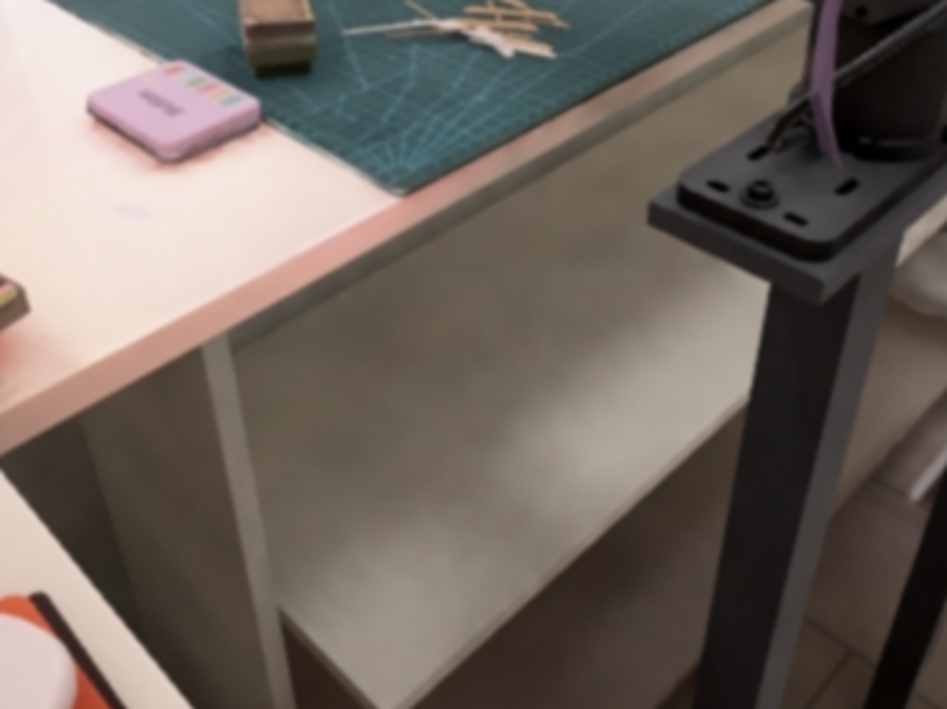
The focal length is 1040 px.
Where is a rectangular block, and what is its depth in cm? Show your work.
Pixel: (267, 34)
Edge pixels: (240, 33), (314, 24)
Apparent size = sqrt((314 - 240)^2 + (33 - 24)^2) = 75 px
Actual size ≈ 3.8 cm
Distance from the camera = focal length * actual size / apparent size = 1040 * 3.8 / 75 = 52.7 cm
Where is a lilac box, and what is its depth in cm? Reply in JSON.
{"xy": [175, 93], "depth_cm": 52.5}
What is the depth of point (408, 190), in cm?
46.1
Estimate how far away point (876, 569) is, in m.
1.512
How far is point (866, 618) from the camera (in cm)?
144.7
